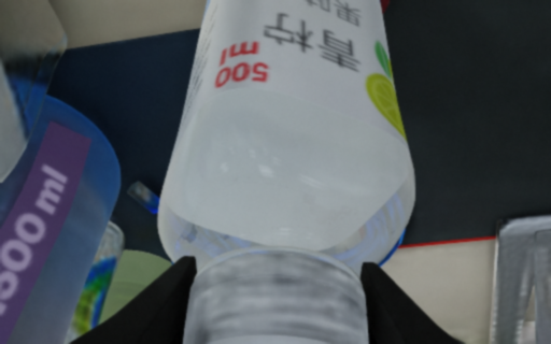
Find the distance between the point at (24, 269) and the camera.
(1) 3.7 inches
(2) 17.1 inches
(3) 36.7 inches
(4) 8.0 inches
4
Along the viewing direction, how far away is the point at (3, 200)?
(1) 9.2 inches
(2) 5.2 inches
1
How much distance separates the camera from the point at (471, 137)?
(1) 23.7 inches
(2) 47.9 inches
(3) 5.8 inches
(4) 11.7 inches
4
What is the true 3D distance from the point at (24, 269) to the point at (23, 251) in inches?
0.3 inches
